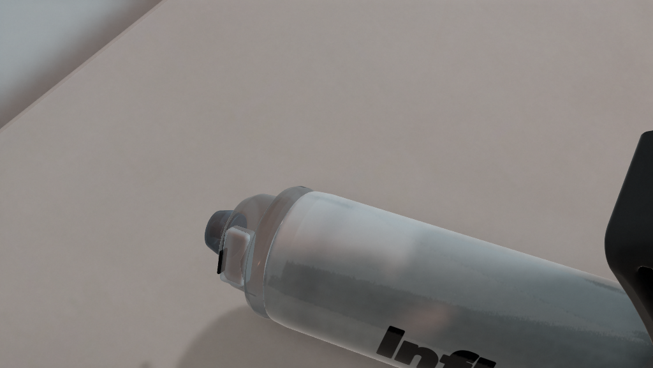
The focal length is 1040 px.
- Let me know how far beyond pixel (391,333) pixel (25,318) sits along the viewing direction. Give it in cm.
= 6.9
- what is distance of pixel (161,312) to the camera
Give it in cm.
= 30.2
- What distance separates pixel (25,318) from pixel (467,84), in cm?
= 15.7
